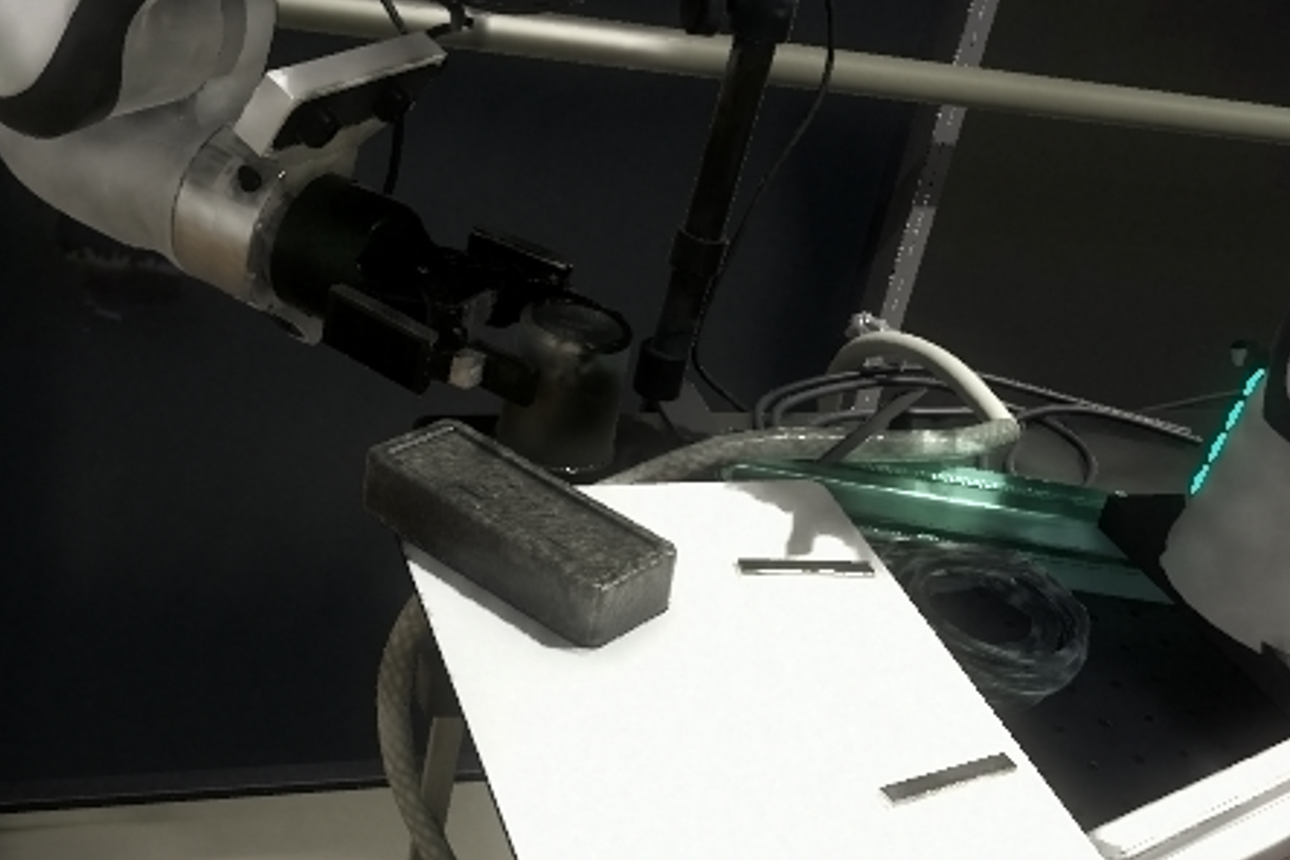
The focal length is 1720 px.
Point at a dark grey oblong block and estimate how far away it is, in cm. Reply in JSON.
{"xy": [521, 518], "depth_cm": 65.8}
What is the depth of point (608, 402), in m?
0.85
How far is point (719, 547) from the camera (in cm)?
71.8
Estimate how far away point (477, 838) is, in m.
1.96
